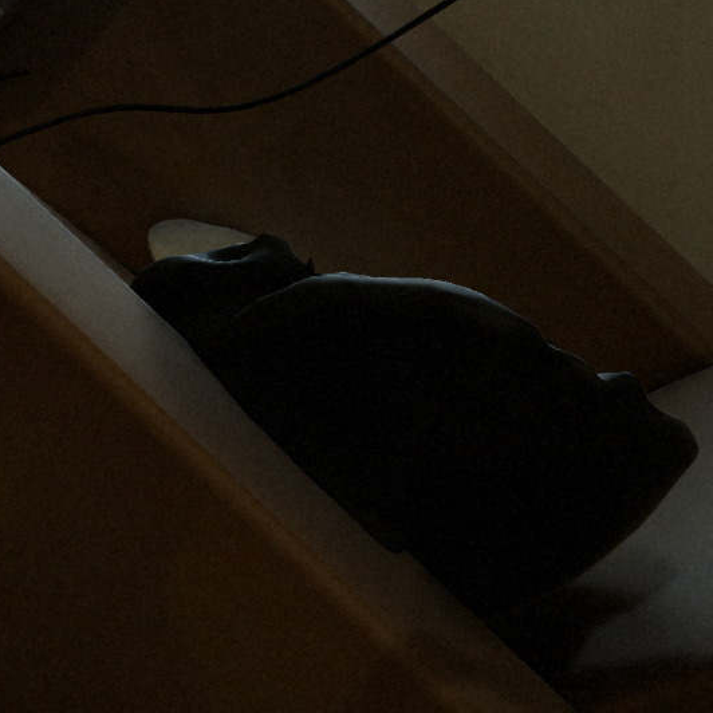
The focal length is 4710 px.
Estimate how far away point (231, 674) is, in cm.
290.6
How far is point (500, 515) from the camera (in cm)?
291.8
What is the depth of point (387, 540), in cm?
294.1
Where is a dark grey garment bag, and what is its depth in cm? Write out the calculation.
Location: (329, 373)
Opposite edges: (267, 234), (607, 554)
Apparent size = √((607 - 267)² + (554 - 234)²) = 467 px
Actual size ≈ 29.6 cm
Distance = focal length · actual size / apparent size = 4710 · 29.6 / 467 = 298.5 cm
